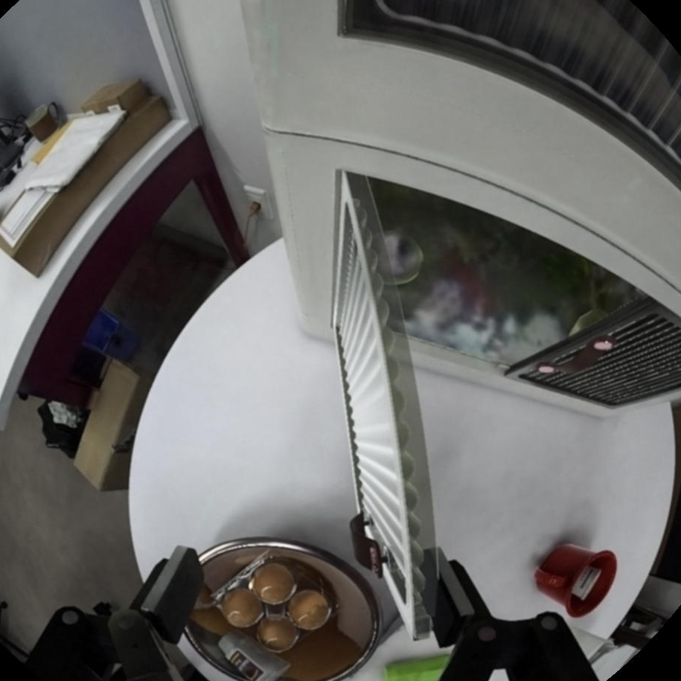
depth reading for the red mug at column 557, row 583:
22 centimetres.
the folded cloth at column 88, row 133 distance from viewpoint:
36 centimetres.
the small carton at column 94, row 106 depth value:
35 centimetres.
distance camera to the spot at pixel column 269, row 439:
32 centimetres.
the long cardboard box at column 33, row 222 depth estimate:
31 centimetres.
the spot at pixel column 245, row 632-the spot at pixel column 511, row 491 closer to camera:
The spot at pixel column 245, row 632.
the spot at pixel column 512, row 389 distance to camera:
34 centimetres.
